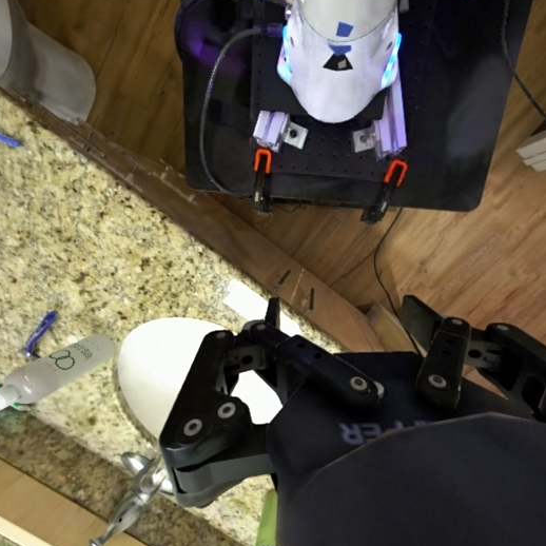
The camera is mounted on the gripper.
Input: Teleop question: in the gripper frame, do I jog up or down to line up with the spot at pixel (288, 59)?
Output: Shift up.
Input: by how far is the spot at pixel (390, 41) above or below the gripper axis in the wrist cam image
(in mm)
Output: Jog 255 millimeters up.
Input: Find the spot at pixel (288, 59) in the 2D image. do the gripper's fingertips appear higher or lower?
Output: The gripper's fingertips are lower in the 2D image.
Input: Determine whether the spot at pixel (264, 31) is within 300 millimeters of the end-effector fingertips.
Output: no
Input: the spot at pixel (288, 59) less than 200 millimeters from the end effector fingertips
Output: no
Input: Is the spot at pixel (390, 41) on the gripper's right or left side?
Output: Right, no doubt.
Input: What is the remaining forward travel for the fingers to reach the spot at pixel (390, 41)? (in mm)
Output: 210 millimeters from the fingertips.
